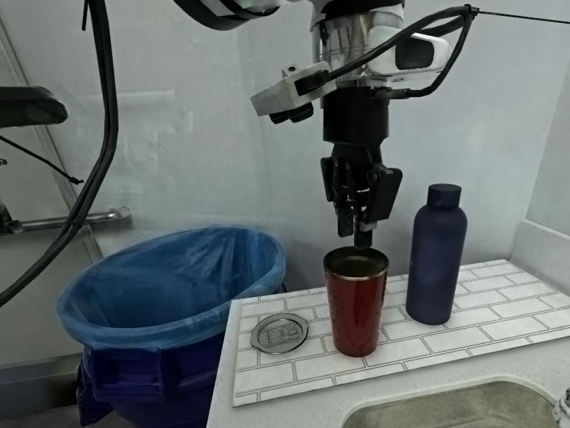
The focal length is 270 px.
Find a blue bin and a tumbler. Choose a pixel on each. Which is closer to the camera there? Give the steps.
Blue bin: at (213, 269), depth ≈ 103.4 cm
Tumbler: at (360, 316), depth ≈ 35.2 cm
Depths: 35.2 < 103.4
Closer to the camera: tumbler
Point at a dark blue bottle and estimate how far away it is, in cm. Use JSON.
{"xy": [436, 291], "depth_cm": 41.0}
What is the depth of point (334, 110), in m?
0.264
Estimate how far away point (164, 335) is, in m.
0.517
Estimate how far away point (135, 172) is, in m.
0.971
